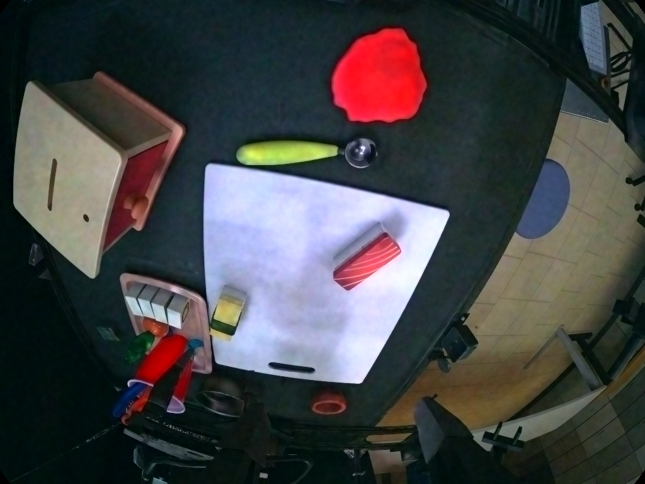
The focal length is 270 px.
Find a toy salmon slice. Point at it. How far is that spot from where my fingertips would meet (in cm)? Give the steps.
Where the fingertips would meet: pixel (343, 407), depth ≈ 10.8 cm
Toy salmon slice: pixel (359, 266), depth ≈ 27.9 cm
Ahead = object depth - fingertip depth = 27.9 - 10.8 = 17.1 cm
Right of the fingertips ≈ 2.9 cm
Down from the fingertips ≈ -5.0 cm
Total distance = √(ahead² + right² + down²) = √(17.1² + 2.9² + (-5.0)²) = 18.1 cm
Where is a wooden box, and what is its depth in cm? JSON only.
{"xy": [72, 198], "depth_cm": 16.2}
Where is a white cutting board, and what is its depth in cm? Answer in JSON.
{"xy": [315, 317], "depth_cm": 36.7}
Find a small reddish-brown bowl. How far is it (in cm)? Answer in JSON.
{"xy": [337, 401], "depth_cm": 44.8}
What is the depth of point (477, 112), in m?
0.232
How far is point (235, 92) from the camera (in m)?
0.227
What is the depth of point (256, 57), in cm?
21.0
